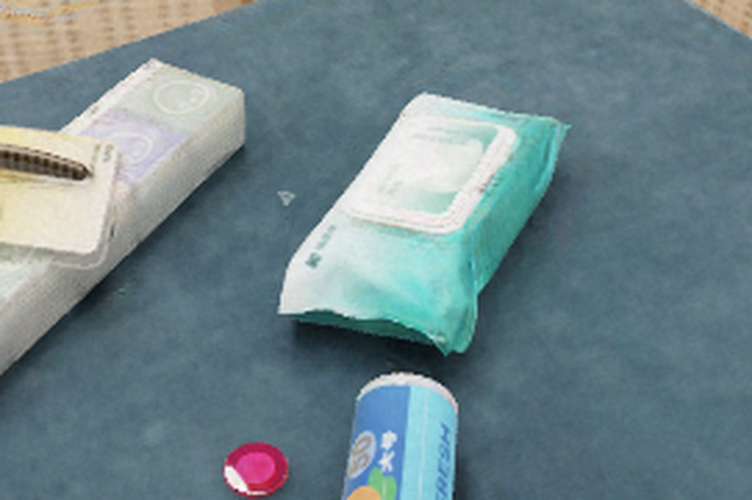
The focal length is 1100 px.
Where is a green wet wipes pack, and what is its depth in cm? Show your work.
Position in the image: (400, 206)
Opposite edges: (352, 182), (501, 257)
Size in pixels = sqrt((501 - 352)^2 + (257 - 182)^2) = 167 px
True size: about 8.9 cm
Depth = focal length * true size / size in pixels = 1100 * 8.9 / 167 = 58.6 cm
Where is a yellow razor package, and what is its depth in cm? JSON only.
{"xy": [40, 184], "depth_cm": 60.3}
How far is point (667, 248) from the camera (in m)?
0.601
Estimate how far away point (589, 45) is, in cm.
75.2
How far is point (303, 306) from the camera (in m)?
0.549
